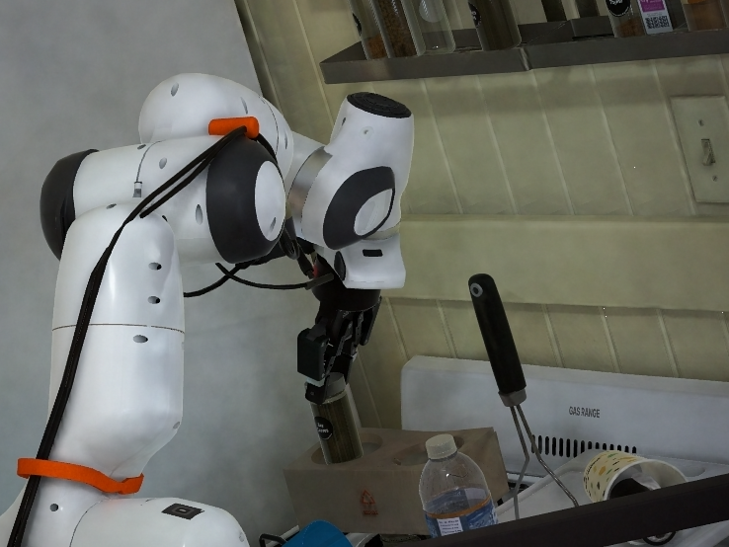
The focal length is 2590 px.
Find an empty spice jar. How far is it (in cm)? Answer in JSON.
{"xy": [426, 12], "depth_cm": 275.3}
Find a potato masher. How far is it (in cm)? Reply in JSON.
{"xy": [504, 351], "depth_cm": 245.7}
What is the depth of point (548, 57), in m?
2.60
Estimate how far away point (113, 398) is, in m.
2.10
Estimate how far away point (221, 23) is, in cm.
294.2
